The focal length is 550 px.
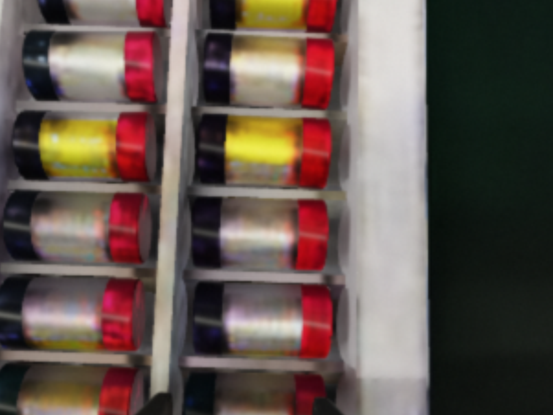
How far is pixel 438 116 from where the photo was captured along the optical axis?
0.556 feet

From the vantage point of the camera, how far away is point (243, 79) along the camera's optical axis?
0.147 m

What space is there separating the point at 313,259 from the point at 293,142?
0.099 ft

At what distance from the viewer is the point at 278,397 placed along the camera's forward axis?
12.8 cm

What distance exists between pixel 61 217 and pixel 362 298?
7.6 cm

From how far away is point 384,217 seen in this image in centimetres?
13.6

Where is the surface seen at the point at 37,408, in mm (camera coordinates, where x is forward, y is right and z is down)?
(124, -57, 48)

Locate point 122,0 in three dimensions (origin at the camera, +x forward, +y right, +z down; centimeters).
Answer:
(15.1, -4.2, -5.5)

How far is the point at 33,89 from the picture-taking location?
147mm

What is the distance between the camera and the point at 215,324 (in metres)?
0.130

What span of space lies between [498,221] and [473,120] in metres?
0.031

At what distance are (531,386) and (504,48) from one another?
100 mm

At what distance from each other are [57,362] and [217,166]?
0.214 ft

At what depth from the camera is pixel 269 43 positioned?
0.486ft

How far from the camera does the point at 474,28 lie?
0.579 feet

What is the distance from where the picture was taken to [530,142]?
0.169m

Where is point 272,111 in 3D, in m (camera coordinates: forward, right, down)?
(0.154, -0.001, -0.026)
